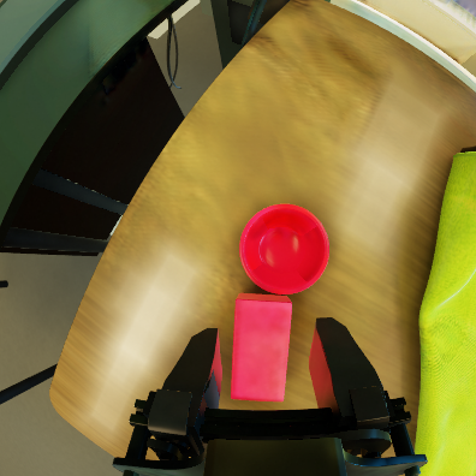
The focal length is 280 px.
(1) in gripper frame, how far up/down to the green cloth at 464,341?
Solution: You'd move 44 millimetres down.
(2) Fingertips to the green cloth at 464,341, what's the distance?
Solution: About 153 millimetres straight-line.
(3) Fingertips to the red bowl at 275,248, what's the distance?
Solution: About 65 millimetres straight-line.
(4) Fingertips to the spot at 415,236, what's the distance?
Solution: About 125 millimetres straight-line.
